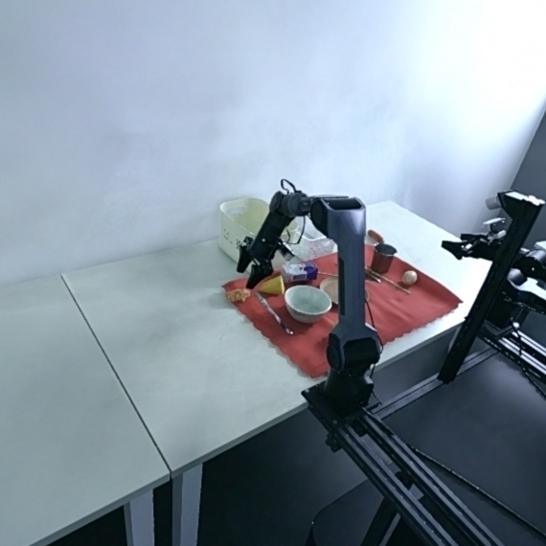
Let me know the depth of the silver metal cup at (379, 259). (in m) 1.44 meters
How far does the white bowl at (307, 300) lie from the point of view of this shot? (in m) 1.27 meters
So which is further, the spot at (304, 529) or the spot at (374, 542)? the spot at (304, 529)
How far into the scene is the spot at (288, 504), counting from the camera? (in m) 1.56 meters
